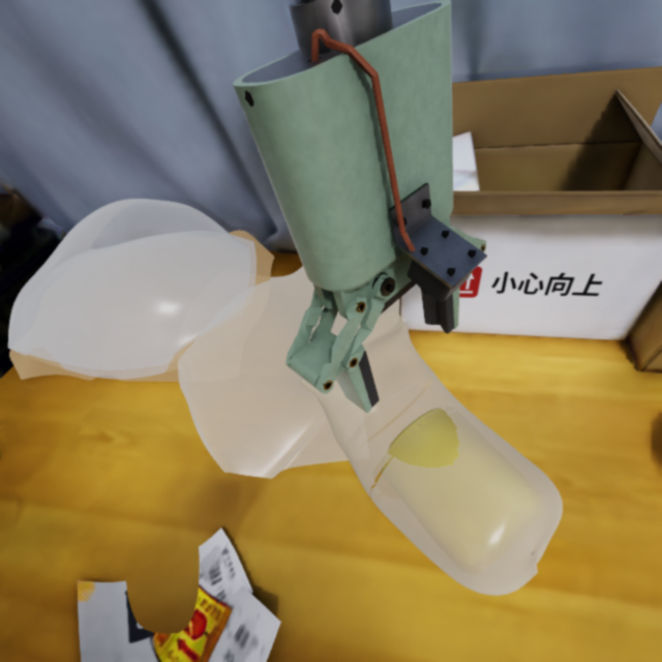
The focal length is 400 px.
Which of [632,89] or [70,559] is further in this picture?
[632,89]

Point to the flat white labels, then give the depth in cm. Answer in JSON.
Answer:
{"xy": [106, 628], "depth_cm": 28.3}

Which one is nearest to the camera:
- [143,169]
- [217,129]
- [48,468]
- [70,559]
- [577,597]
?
[577,597]

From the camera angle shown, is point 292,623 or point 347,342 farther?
point 292,623

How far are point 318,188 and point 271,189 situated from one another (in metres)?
0.313

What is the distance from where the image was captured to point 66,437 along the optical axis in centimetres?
40.6

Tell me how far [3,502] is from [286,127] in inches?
16.92

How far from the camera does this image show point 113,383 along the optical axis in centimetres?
44.9

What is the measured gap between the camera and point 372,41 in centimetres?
13.9

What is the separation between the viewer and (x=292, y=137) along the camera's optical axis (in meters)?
0.142

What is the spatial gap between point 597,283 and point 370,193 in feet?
0.950

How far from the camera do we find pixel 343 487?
1.095 ft

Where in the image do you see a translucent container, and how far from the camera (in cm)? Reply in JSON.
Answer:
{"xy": [434, 495], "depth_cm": 25.4}

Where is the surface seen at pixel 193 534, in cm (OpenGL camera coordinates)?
(-11.2, -16.6, -32.3)

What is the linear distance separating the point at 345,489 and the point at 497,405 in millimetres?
160

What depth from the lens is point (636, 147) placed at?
0.379 meters

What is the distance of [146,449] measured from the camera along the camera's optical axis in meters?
0.384

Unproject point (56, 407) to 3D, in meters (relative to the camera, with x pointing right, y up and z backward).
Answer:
(-0.302, -0.084, -0.435)

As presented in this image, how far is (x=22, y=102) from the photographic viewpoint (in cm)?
45.4
